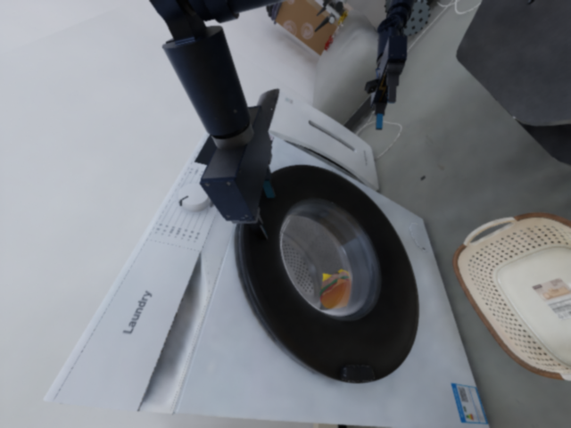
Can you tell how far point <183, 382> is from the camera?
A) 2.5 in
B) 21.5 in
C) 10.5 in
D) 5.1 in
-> C
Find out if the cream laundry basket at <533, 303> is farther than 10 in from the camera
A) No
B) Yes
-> B
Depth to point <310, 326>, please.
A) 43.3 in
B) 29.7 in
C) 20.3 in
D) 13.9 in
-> D
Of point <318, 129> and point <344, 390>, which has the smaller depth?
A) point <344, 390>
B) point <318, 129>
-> A
